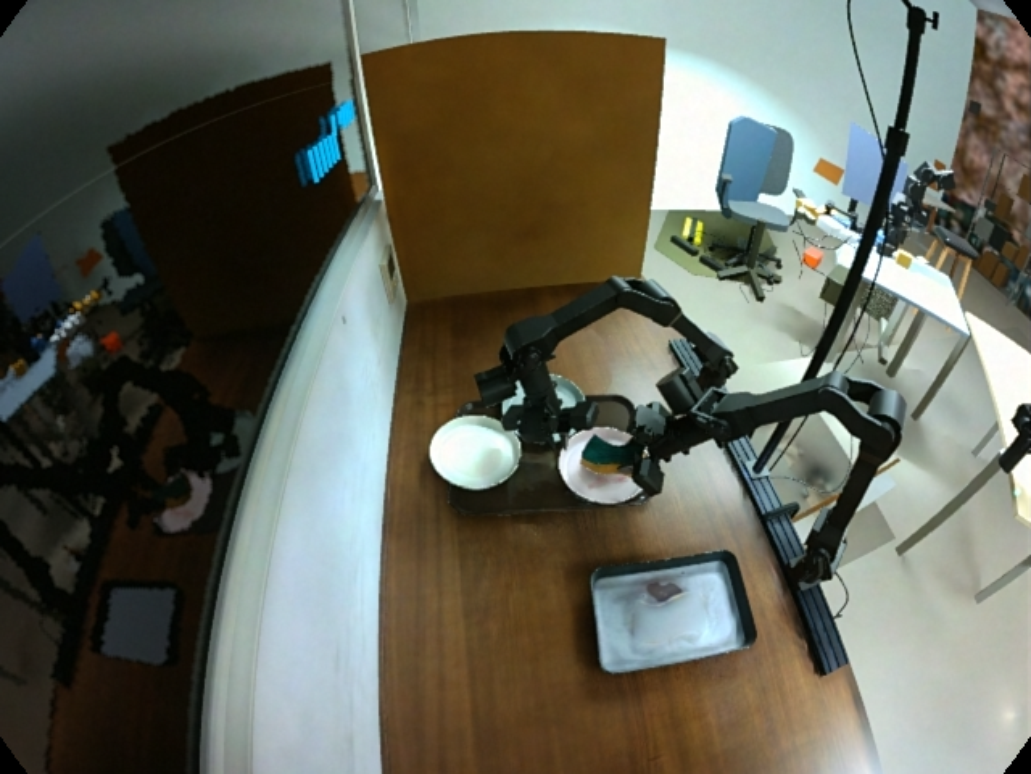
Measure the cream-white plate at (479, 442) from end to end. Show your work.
Real span ≈ 18.6 cm
Opposite edges: (430, 452), (520, 452)
Span in the image = 520 - 430 = 90 px
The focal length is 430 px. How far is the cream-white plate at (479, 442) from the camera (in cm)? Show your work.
Depth = focal length * real span / span in the image = 430 * 18.6 / 90 = 88.9 cm
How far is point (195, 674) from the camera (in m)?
0.233
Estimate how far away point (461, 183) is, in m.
1.084
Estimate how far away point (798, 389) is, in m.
0.490
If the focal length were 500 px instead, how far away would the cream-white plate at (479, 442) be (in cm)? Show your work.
Depth = focal length * real span / span in the image = 500 * 18.6 / 90 = 103.3 cm
